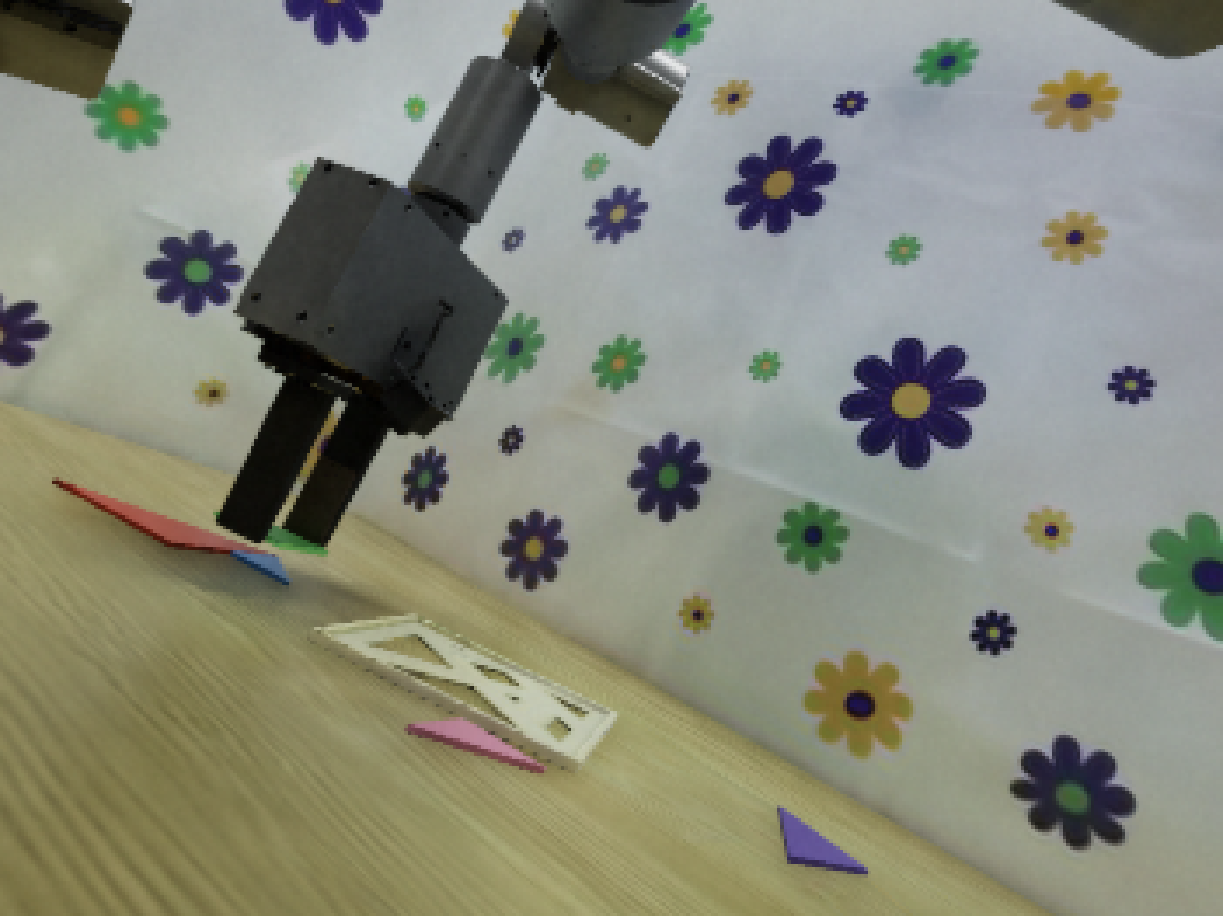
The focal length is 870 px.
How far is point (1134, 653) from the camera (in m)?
0.523
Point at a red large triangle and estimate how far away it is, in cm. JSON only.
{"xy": [172, 534], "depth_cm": 44.2}
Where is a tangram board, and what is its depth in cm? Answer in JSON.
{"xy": [531, 698], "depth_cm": 44.0}
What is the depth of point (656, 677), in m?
0.661
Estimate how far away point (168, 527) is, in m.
0.454
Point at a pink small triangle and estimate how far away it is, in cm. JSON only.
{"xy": [461, 729], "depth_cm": 33.7}
